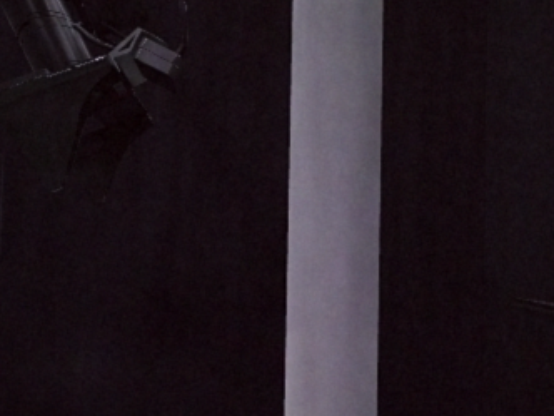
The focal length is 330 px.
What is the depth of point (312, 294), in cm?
7.0
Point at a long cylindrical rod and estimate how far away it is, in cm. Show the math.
Pixel: (319, 238)
Endpoints: (288, 239), (378, 241)
Size in the image = √((378 − 288)² + (241 − 239)²) = 90 px
True size ≈ 2.0 cm
Distance from the camera = focal length × true size / size in the image = 330 × 2.0 / 90 = 7.3 cm
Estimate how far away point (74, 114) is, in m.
0.278
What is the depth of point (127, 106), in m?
0.363
